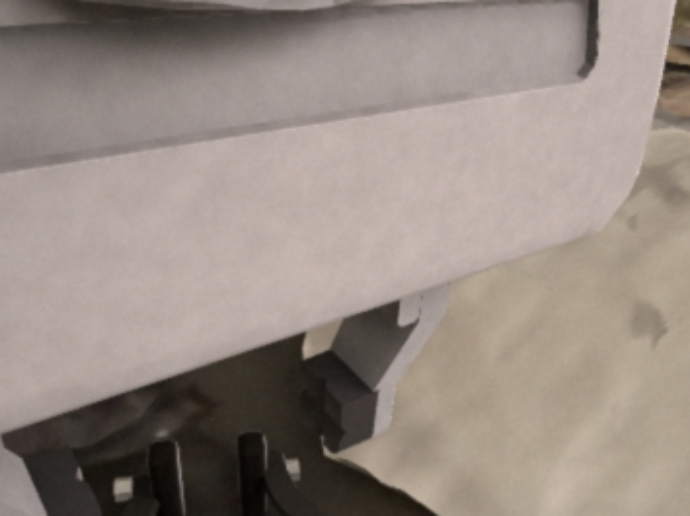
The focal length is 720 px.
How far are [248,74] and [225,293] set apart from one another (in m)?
0.032

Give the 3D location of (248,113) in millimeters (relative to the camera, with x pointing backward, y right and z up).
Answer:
(-102, -13, 20)

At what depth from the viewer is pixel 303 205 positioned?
11.1cm

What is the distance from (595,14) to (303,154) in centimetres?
6.3

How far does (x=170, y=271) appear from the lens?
10.3 centimetres

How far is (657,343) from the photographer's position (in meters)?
0.264

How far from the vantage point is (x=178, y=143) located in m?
0.097

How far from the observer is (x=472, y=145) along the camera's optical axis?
0.126 metres

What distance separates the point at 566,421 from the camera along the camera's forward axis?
274 mm

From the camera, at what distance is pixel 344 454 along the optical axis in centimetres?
30.4

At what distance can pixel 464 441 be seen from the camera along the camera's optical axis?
290 millimetres

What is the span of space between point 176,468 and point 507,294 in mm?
152

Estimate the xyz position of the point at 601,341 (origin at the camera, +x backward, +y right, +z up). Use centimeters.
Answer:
(-27.6, 10.2, -3.3)

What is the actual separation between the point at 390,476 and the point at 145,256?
220 mm

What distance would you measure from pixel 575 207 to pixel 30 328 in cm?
10.8

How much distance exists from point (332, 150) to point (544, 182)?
53 millimetres

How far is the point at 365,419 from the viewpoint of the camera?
161 millimetres

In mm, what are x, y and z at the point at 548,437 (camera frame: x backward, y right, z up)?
(-276, 81, -71)
